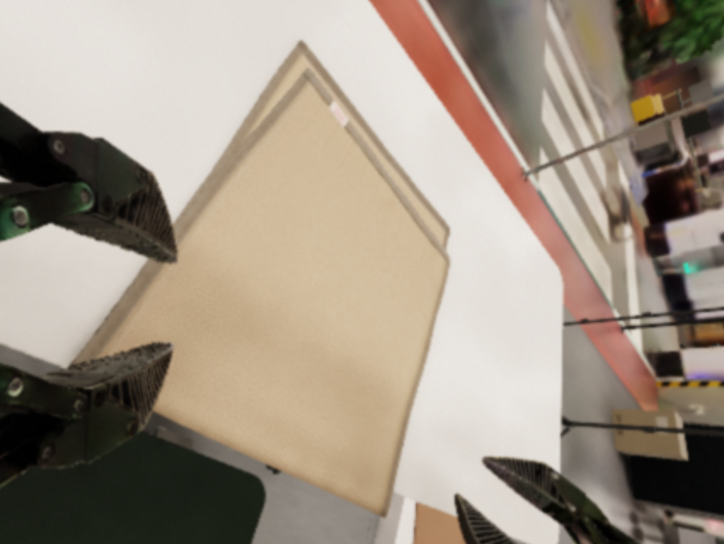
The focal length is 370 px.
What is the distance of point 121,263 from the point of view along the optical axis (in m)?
0.24

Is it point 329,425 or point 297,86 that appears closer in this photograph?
point 329,425

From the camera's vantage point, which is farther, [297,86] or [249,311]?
[297,86]

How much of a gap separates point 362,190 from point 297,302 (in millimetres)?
180

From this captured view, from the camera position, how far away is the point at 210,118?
329 millimetres

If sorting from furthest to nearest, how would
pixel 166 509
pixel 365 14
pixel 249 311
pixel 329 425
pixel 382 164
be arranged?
pixel 166 509 > pixel 365 14 > pixel 382 164 > pixel 329 425 > pixel 249 311

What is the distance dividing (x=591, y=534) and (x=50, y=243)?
0.46m

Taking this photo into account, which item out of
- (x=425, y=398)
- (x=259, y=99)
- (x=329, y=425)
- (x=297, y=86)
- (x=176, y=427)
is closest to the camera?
(x=329, y=425)

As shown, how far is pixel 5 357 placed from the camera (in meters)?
0.69

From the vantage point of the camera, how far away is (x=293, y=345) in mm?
337

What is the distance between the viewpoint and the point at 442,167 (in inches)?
25.19

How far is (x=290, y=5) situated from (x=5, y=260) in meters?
0.40

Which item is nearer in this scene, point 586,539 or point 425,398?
point 586,539

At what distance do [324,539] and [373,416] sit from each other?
1133mm

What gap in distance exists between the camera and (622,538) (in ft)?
1.03

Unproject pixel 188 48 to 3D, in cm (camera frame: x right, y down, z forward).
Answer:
(-15.6, -19.5, 32.8)

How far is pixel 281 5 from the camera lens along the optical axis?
17.11 inches

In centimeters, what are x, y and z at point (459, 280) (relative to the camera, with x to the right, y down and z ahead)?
(14.1, 1.8, 60.8)

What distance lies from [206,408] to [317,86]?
0.37 metres

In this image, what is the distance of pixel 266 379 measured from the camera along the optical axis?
1.001ft

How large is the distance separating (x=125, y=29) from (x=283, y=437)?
356mm

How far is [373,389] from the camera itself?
15.96 inches

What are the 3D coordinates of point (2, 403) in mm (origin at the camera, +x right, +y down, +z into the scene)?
(-84, 31, 71)
